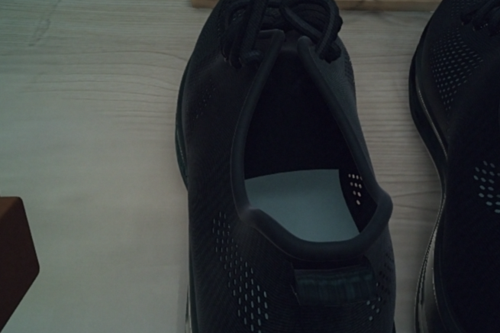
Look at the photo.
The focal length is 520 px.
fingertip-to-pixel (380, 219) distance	62 mm
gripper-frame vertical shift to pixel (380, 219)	29 mm down
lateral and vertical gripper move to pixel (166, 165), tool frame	63 mm left / 86 mm down
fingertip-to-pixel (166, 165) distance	231 mm
